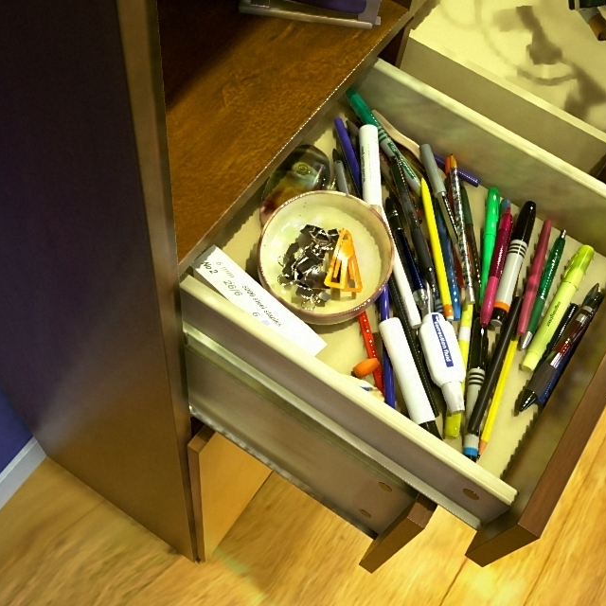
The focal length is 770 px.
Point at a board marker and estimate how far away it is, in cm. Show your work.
Pixel: (394, 345)
Endpoints: (387, 320), (424, 422)
Apparent size = √((424 - 387)² + (422 - 320)²) = 109 px
Real size ≈ 8.8 cm
Depth = focal length × real size / apparent size = 770 × 8.8 / 109 = 62.2 cm
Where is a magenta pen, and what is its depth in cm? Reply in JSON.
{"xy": [484, 321], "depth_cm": 64.3}
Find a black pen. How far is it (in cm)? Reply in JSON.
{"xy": [423, 259], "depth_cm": 67.3}
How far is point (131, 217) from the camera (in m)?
0.46
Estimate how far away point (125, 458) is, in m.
1.06
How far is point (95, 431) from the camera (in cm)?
104.1
